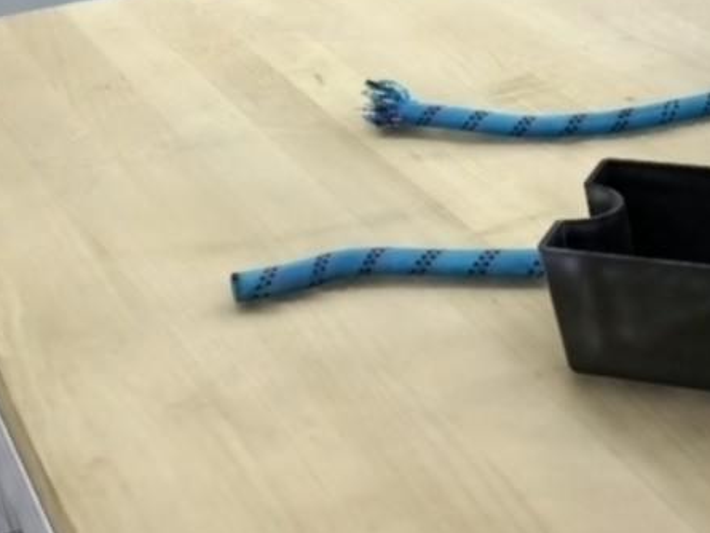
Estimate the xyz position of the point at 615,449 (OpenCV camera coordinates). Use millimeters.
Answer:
(98, 69, 634)

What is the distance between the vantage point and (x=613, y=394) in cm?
66.9

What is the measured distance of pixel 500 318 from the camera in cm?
73.5

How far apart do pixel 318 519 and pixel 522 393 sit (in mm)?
112

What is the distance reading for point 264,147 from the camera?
3.085ft

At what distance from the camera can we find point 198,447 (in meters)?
0.661

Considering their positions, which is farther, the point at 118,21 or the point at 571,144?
the point at 118,21

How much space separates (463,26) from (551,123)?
21.1cm

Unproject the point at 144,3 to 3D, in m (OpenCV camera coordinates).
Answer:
(-0.150, -0.187, 1.208)

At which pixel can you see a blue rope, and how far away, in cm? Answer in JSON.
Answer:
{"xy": [495, 260], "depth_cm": 76.3}

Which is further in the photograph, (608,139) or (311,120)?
(311,120)

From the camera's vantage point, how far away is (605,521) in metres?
0.593

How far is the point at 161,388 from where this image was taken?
706 mm

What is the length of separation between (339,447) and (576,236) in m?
0.130

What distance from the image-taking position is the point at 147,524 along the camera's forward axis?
0.617 m

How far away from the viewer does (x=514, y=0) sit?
1.142 m

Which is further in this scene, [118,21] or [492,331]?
[118,21]

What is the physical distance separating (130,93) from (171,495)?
0.456 m
